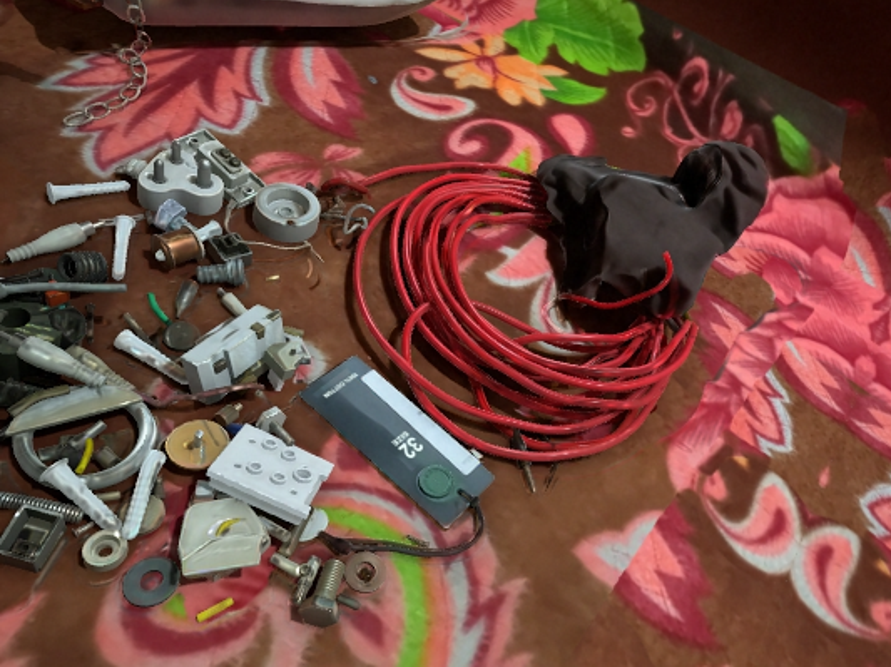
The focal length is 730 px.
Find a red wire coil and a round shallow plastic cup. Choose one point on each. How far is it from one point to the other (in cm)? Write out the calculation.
Red wire coil: at (443, 321), depth: about 44.0 cm
Round shallow plastic cup: at (298, 218), depth: about 45.3 cm
Gap in the image plane: about 11.2 cm
Depth gap = 45.3 - 44.0 = 1.3 cm
Total distance = sqrt(gap in the image plane^2 + depth gap^2) = sqrt(11.2^2 + 1.3^2) = 11.3 cm
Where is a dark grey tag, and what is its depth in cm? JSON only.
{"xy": [356, 410], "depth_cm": 39.6}
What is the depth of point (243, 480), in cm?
32.8
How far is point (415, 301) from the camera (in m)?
0.455
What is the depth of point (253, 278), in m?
0.432
